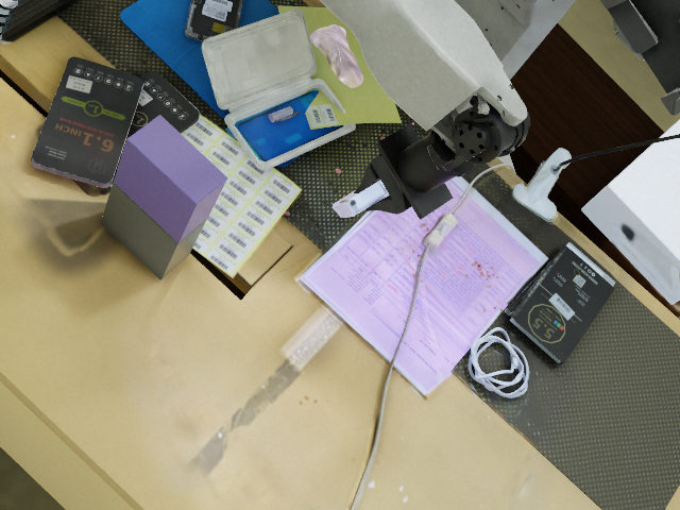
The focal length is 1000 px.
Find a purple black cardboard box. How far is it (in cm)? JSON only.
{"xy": [158, 158], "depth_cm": 103.6}
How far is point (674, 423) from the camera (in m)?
1.348
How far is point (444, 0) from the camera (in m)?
1.067
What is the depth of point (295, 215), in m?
1.289
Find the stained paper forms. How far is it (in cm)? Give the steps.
Pixel: (453, 268)
Opposite edges: (423, 269), (489, 326)
Apparent size = sqrt((489 - 423)^2 + (326 - 269)^2) = 87 px
Real size ≈ 11.4 cm
Distance from the camera = focal length * real size / apparent size = 1000 * 11.4 / 87 = 131.0 cm
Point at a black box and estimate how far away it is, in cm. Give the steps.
Pixel: (541, 308)
Opposite edges: (535, 281), (591, 324)
Apparent size = sqrt((591 - 535)^2 + (324 - 281)^2) = 71 px
Real size ≈ 9.5 cm
Distance from the camera = focal length * real size / apparent size = 1000 * 9.5 / 71 = 133.8 cm
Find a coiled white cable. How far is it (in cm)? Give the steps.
Pixel: (516, 362)
Opposite edges: (477, 340), (520, 395)
Apparent size = sqrt((520 - 477)^2 + (395 - 340)^2) = 70 px
Real size ≈ 8.8 cm
Distance from the camera = focal length * real size / apparent size = 1000 * 8.8 / 70 = 125.7 cm
